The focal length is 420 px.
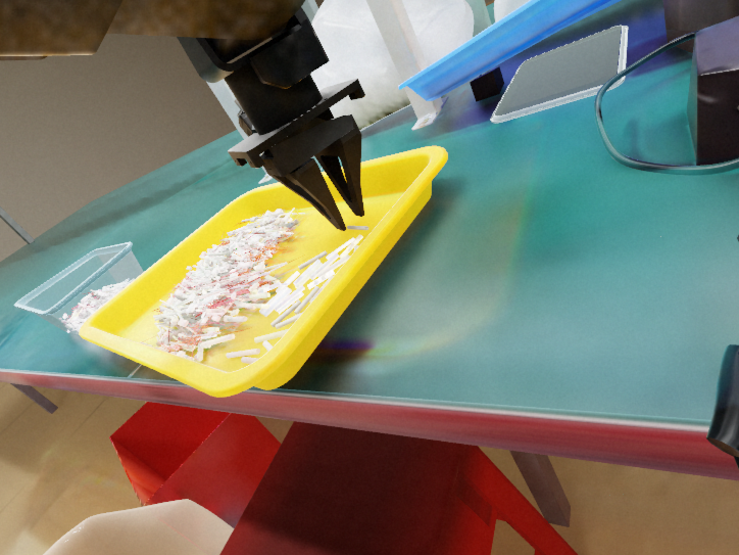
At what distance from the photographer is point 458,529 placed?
463mm

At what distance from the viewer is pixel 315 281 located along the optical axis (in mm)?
326

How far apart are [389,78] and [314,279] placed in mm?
342

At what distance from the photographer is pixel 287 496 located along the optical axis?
54.5 cm

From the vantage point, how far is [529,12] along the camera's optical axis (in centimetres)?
36.8

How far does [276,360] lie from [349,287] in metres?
0.078

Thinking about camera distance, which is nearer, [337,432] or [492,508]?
[492,508]

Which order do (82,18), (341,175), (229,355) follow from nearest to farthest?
(82,18)
(229,355)
(341,175)

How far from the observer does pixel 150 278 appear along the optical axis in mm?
466

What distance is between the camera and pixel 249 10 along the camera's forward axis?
208 mm

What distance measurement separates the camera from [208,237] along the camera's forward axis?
512 mm

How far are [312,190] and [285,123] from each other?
0.169ft

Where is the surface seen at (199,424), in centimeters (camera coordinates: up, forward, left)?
(-48.9, 142.2, 58.4)

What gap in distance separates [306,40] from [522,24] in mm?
211

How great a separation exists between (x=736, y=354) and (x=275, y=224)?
1.299 ft

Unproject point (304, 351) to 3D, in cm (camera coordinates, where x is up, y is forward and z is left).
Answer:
(-4.3, 25.2, 4.1)

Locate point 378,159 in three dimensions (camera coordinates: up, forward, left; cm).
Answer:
(11.3, 39.9, -0.5)

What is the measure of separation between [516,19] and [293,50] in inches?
8.68

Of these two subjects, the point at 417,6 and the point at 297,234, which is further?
the point at 417,6

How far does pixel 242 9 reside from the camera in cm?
20.2

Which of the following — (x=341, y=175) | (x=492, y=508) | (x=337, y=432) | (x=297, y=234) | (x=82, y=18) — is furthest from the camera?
(x=337, y=432)

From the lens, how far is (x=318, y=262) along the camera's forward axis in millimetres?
354
